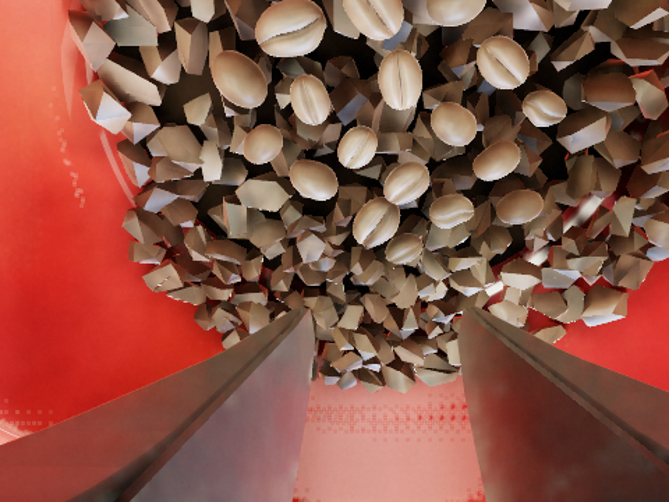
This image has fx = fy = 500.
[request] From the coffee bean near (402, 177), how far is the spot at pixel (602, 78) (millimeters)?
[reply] 40 mm or so.
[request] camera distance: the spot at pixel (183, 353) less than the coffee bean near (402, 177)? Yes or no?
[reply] No.
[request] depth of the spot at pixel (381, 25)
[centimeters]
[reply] It's 7.4 cm away.
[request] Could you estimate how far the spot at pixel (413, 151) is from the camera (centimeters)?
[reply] Approximately 9.7 cm.
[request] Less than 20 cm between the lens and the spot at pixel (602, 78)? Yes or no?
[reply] Yes.
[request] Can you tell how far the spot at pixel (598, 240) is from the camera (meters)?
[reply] 0.108 m or so.
